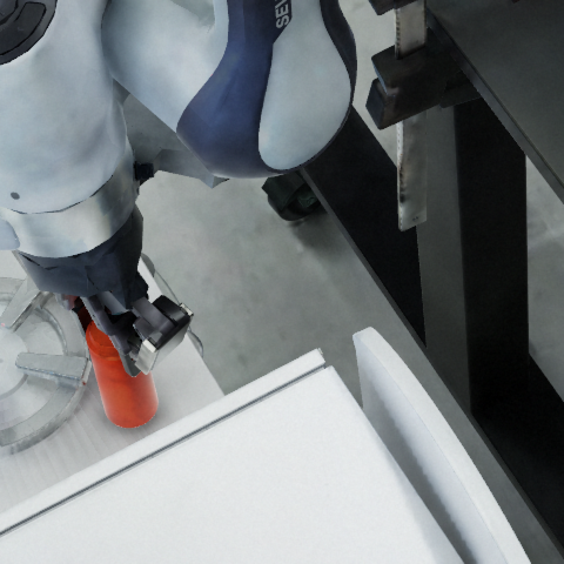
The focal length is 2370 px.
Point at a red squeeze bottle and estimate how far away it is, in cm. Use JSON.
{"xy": [135, 402], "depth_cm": 148.8}
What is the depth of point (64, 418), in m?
1.52
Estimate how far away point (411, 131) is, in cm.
135.9
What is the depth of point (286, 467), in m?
1.06
